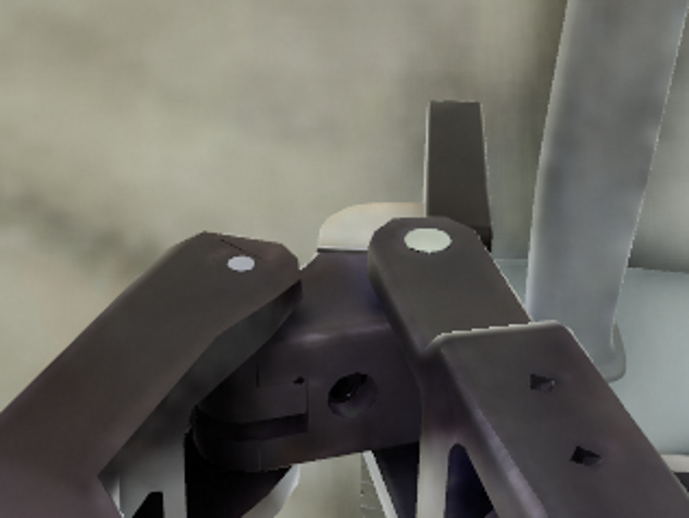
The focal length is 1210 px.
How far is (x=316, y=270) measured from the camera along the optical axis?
0.415 feet

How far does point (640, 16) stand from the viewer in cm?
13.9

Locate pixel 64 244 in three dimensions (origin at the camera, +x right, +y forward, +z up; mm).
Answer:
(-45, 197, 2)

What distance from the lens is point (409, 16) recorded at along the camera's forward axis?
16.6 centimetres

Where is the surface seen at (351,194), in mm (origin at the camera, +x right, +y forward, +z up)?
(1, 190, 10)

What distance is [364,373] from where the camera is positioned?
121 mm

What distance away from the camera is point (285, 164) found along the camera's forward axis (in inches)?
7.34

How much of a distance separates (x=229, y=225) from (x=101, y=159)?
0.076ft

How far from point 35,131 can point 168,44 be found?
28 millimetres

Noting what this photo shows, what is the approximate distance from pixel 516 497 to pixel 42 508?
33mm

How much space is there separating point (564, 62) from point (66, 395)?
0.08m

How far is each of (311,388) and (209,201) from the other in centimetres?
7.9

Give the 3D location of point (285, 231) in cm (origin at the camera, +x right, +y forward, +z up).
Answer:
(-1.0, 19.7, 0.4)

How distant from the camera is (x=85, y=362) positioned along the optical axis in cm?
10.3

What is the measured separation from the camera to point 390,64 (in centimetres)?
17.2

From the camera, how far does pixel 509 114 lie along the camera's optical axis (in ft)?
0.58

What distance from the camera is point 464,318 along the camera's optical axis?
109 mm
